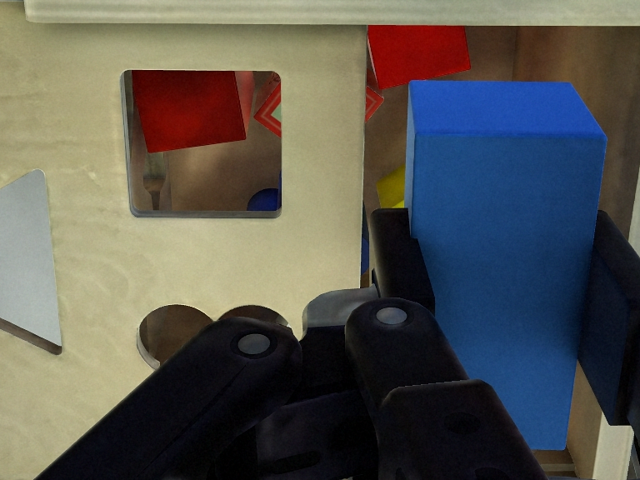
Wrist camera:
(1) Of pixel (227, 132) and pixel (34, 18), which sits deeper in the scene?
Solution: pixel (227, 132)
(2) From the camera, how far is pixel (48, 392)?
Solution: 23.4 cm
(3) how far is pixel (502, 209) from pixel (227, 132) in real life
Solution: 13.3 cm
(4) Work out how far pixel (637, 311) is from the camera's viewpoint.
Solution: 13.3 cm
